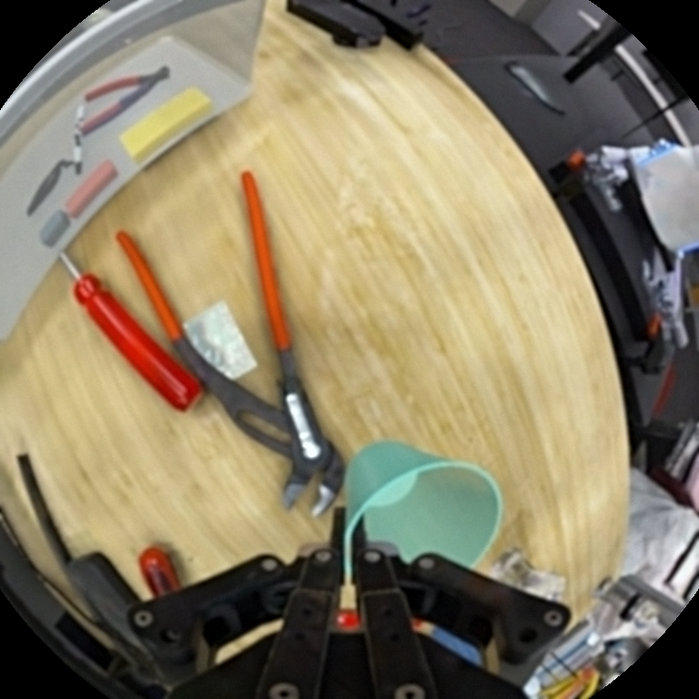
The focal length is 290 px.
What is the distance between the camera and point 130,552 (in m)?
0.16

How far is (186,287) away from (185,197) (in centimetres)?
7.1

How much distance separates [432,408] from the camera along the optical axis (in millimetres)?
200

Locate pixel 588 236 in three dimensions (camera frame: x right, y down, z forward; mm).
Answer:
(319, -151, 277)

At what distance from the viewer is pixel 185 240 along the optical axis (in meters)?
0.17

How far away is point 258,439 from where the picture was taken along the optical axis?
16.9cm

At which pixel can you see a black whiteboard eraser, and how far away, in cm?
(96, 561), 13.5 cm

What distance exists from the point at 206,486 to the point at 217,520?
0.03 meters

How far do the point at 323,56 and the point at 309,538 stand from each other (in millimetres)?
435

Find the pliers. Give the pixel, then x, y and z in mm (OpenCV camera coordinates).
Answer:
(317, 455), at (-20, 65, 171)

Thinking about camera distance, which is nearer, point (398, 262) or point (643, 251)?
point (398, 262)

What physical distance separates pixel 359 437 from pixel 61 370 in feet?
0.79

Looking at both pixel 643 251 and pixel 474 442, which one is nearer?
pixel 474 442

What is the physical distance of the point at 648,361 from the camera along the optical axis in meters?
0.24

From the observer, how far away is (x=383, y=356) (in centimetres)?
19.4

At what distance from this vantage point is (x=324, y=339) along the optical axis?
0.19 m

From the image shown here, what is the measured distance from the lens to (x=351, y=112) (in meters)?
0.19

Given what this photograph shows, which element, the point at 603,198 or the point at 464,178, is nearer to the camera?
the point at 464,178

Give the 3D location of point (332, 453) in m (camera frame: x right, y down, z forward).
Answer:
(-0.011, 0.066, 0.176)
